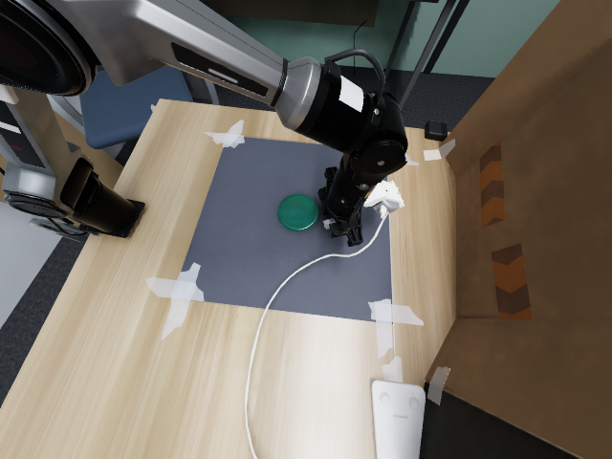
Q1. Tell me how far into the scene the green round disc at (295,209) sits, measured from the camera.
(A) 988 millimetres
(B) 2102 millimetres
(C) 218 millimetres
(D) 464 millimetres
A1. D

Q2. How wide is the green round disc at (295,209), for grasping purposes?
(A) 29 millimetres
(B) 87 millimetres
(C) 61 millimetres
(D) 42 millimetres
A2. B

